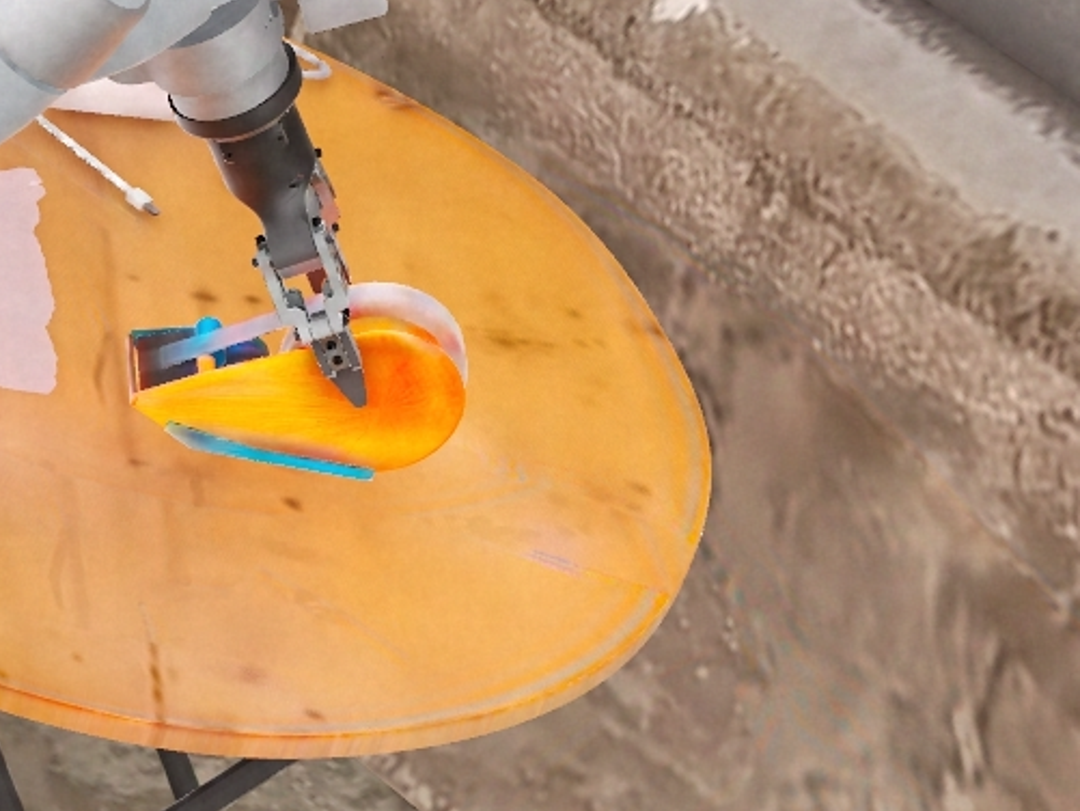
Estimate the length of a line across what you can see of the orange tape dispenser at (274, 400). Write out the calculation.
Physical size ~ 16.6 cm
Edges: (159, 424), (467, 360)
Size in pixels = sqrt((467 - 159)**2 + (424 - 360)**2) = 315 px
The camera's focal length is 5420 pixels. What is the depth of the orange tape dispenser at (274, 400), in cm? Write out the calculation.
Distance = focal length * physical size / size in pixels = 5420 * 16.6 / 315 = 285.6 cm
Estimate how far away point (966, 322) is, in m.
3.244
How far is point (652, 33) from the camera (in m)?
3.354
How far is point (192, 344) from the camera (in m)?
2.837
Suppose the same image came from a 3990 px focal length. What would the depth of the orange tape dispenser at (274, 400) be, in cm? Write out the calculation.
Distance = focal length * physical size / size in pixels = 3990 * 16.6 / 315 = 210.3 cm
